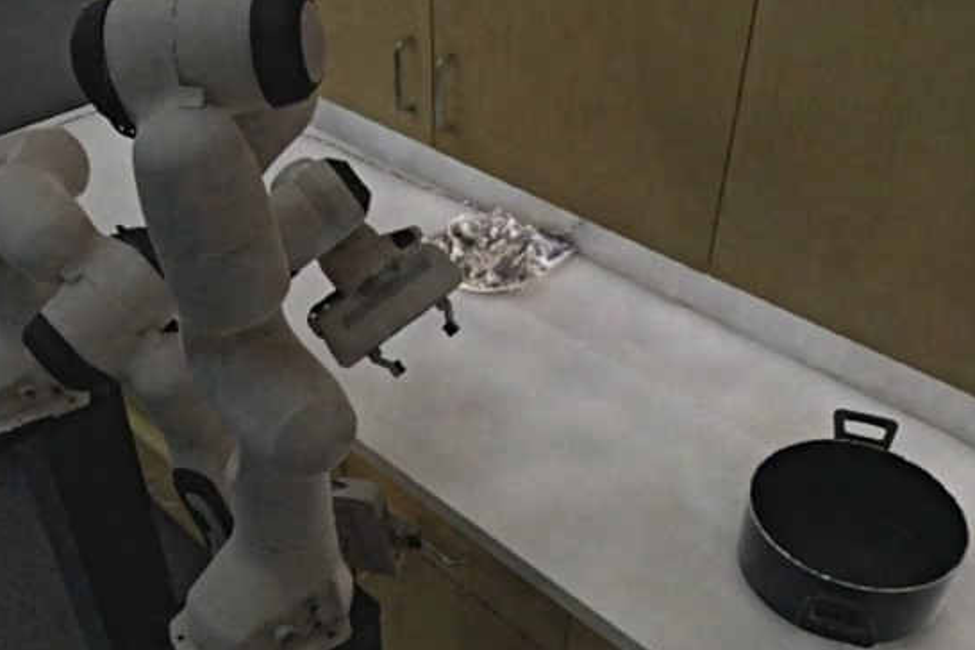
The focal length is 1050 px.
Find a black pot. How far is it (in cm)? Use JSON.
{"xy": [822, 511], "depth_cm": 135.9}
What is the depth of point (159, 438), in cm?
228.7
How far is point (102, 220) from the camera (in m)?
1.996
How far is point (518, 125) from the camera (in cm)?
133.0
